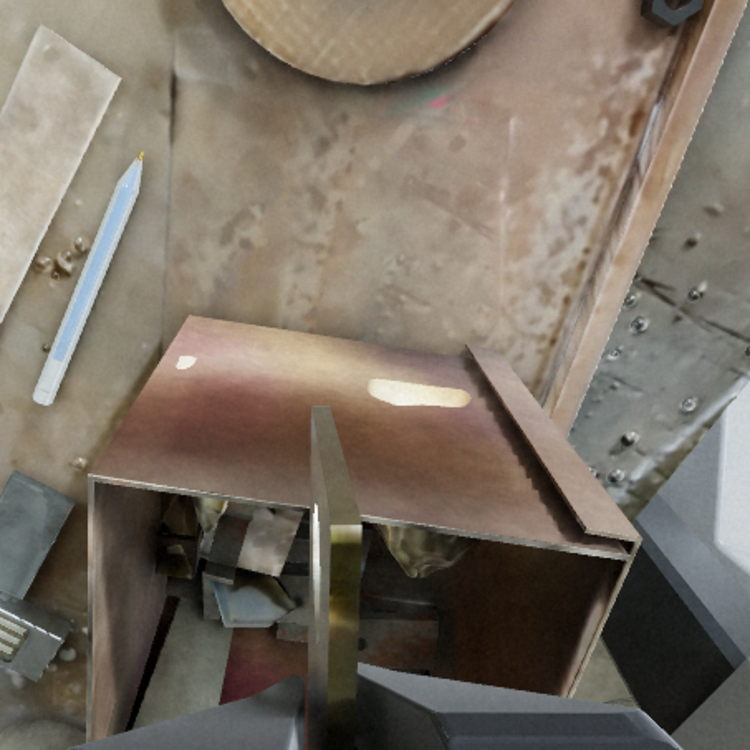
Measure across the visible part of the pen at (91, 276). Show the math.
Real size ≈ 13.7 cm
Edges: (41, 403), (143, 149)
Size in the image = √((143 - 41)² + (403 - 149)²) = 274 px
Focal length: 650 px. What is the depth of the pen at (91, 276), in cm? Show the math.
Distance from the camera = focal length · real size / size in the image = 650 · 13.7 / 274 = 32.5 cm
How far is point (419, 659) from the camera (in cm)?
33.1
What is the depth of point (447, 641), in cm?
32.8
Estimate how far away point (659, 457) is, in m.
0.344
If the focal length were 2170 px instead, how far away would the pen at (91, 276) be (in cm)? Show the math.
Distance from the camera = focal length · real size / size in the image = 2170 · 13.7 / 274 = 108.5 cm
